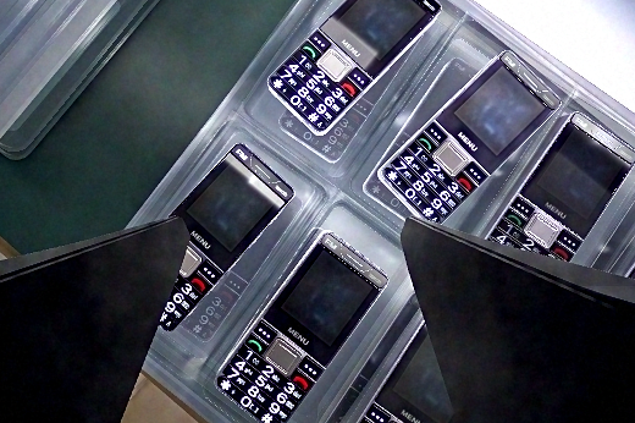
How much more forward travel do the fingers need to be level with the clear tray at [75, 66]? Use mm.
159

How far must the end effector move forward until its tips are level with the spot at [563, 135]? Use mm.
96

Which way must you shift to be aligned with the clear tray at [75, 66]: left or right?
left

